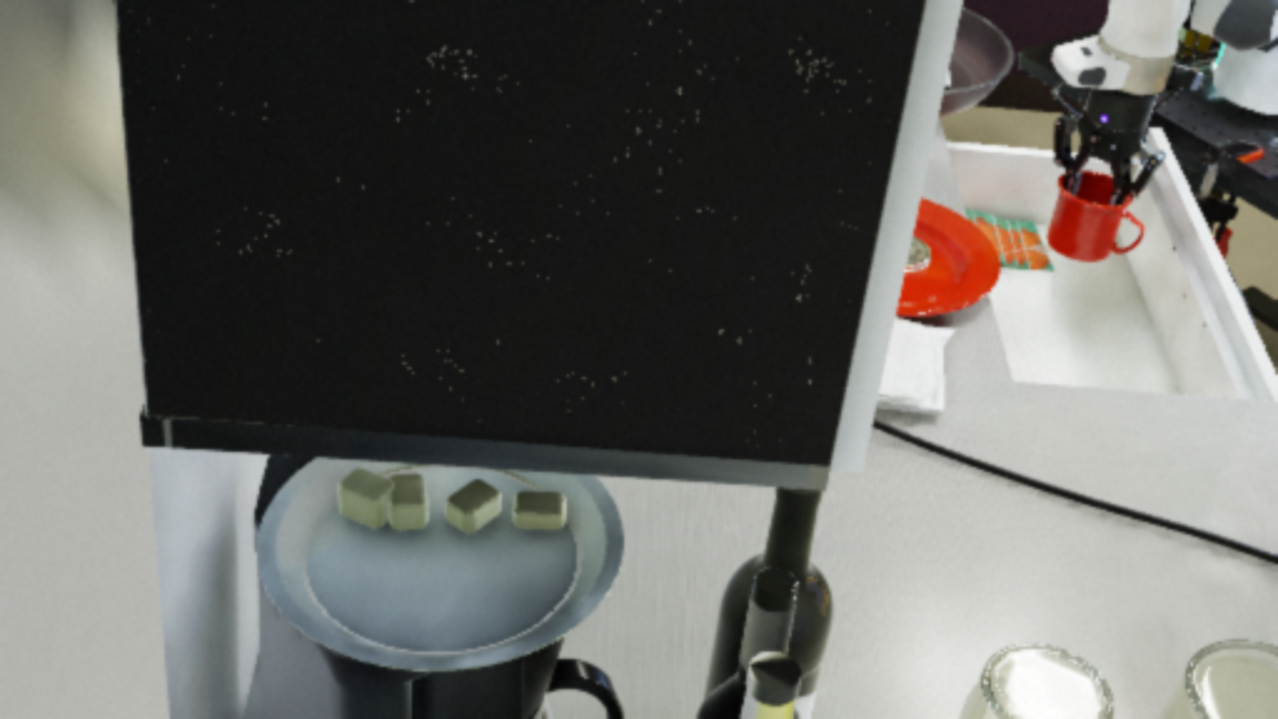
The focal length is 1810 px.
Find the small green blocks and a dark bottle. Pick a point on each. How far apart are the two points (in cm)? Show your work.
Small green blocks: pixel (363, 500), depth ≈ 107.6 cm
Dark bottle: pixel (775, 695), depth ≈ 106.4 cm
Gap in the image plane ≈ 26.9 cm
Depth gap = 107.6 - 106.4 = 1.2 cm
Total distance = √(gap in the image plane² + depth gap²) = √(26.9² + 1.2²) = 26.9 cm
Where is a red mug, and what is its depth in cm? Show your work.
Pixel: (1082, 238)
Opposite edges: (1053, 209), (1145, 229)
Size in the image = √((1145 - 1053)² + (229 - 209)²) = 94 px
Actual size ≈ 11.2 cm
Distance from the camera = focal length × actual size / size in the image = 1810 × 11.2 / 94 = 215.7 cm
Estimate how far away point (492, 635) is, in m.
1.025
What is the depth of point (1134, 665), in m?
1.541
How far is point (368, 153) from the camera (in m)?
0.788
